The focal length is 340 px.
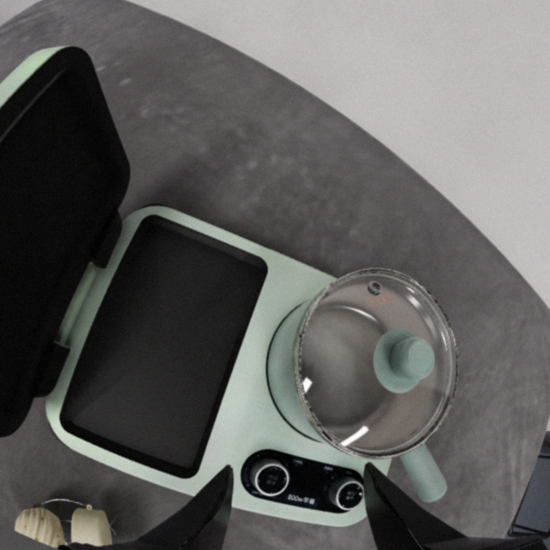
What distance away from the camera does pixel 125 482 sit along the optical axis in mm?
294

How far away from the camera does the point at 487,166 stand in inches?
17.64

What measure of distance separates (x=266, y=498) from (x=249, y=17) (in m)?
0.671

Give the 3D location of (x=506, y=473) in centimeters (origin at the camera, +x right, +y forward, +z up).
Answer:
(39.5, 41.5, -33.0)

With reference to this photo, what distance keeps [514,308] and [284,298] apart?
1.519ft

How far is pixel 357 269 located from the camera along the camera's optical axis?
443mm

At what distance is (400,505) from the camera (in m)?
0.092

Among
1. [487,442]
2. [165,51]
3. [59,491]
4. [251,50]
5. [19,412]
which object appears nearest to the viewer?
[19,412]

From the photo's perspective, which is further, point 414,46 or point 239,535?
point 414,46

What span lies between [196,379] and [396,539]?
0.827 ft

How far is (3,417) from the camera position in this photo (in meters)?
0.189

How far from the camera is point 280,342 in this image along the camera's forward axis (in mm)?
292

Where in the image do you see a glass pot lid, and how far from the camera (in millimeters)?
(363, 395), 228 millimeters

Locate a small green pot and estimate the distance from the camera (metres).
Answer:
(277, 363), 0.285 metres

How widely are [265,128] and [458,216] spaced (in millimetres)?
357

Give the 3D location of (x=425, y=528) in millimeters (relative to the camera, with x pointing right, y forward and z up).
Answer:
(46, 77, -77)

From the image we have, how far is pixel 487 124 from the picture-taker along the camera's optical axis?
39.5 cm

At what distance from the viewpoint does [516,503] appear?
0.404 metres

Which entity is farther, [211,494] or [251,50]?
[251,50]
